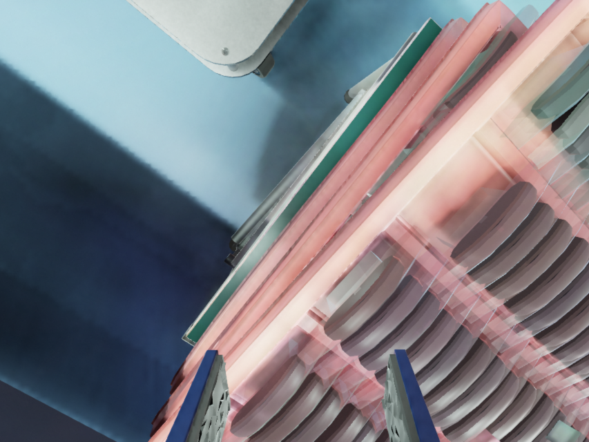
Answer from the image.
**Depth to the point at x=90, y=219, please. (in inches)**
Approximately 38 in.

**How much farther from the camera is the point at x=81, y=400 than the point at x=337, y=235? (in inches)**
That's about 29 in.

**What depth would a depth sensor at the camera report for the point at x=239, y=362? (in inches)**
It's about 12 in away.

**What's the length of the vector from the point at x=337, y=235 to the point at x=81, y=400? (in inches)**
Roughly 45 in in a straight line.

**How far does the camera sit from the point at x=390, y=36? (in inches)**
Its depth is about 35 in.

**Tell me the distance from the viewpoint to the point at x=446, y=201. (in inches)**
Somewhere near 12 in.

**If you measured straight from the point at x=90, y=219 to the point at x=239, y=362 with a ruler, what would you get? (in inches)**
About 33 in, straight-line.

